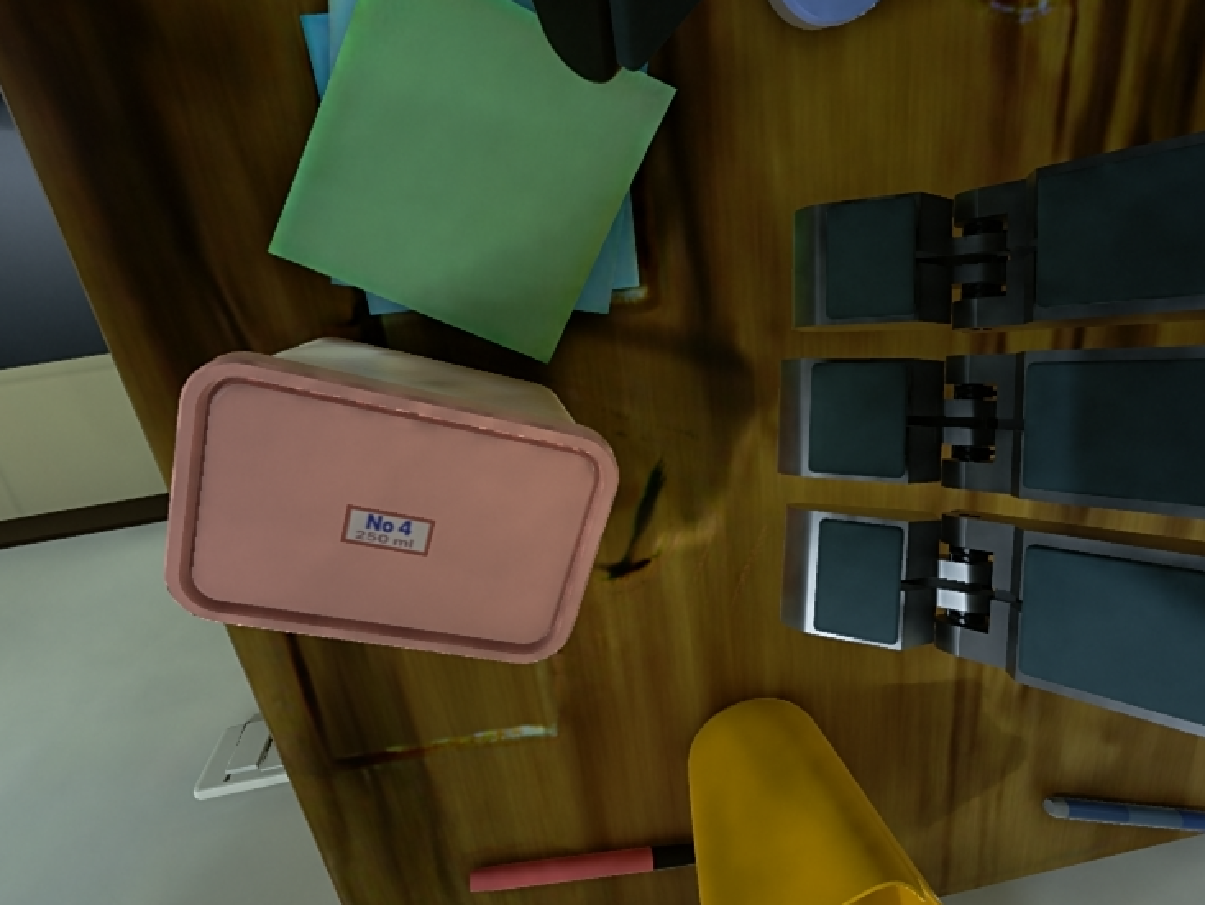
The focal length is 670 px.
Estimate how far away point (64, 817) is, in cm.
51.9
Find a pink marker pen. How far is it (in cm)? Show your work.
Pixel: (511, 877)
Edge pixels: (469, 881), (653, 858)
Span in the image = √((653 - 469)² + (881 - 858)²) = 185 px
Physical span ≈ 8.9 cm
Distance = focal length × physical span / span in the image = 670 × 8.9 / 185 = 32.2 cm
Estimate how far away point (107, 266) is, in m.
0.214
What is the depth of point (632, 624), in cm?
29.0
